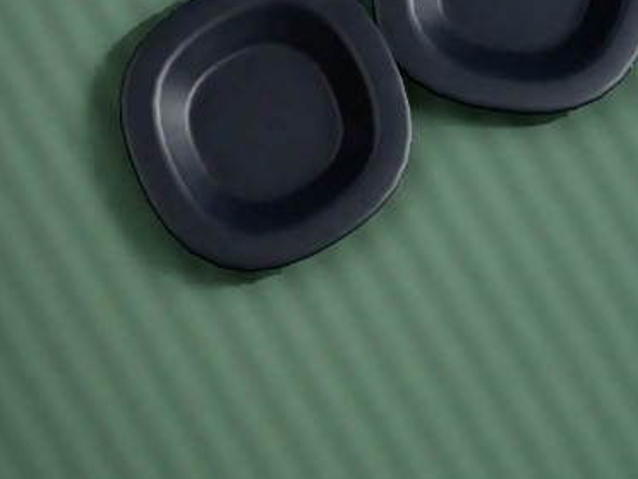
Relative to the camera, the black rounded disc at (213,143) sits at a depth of 808 millimeters.
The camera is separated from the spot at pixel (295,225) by 800 millimeters.
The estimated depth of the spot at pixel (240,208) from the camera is 804 millimeters.
